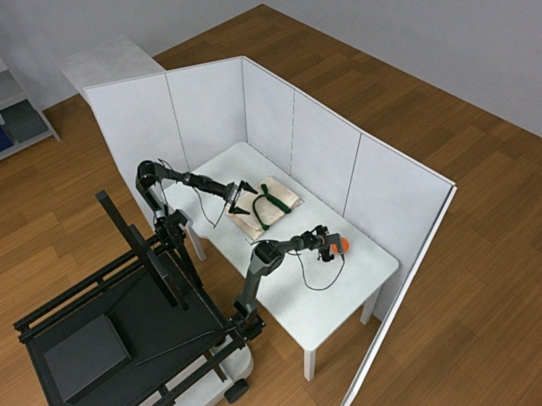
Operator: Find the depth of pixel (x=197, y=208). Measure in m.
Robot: Depth: 2.06 metres.
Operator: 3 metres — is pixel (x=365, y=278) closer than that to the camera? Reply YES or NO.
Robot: YES
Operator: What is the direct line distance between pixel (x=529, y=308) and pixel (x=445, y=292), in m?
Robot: About 0.48 metres apart.
